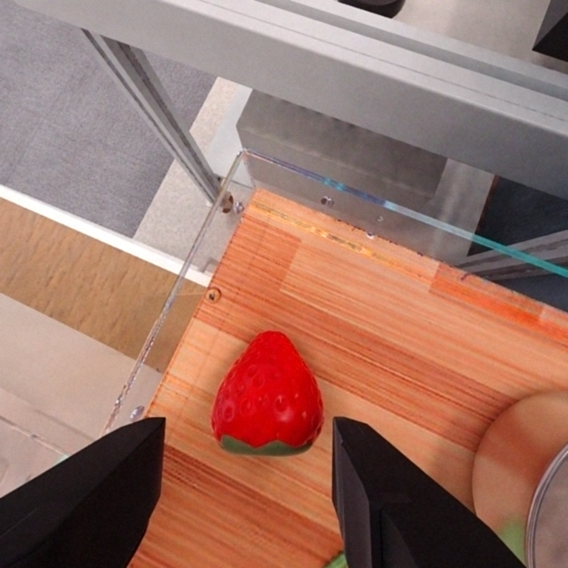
Q1. What distance is the red strawberry seen at [276, 417] from the camera at?
A1. 2.5 inches

Q2. What distance is pixel [364, 112] from the camera at?
A2. 6.1 inches

Q3. What distance is pixel [487, 107] from the camera at?
A3. 4.9 inches

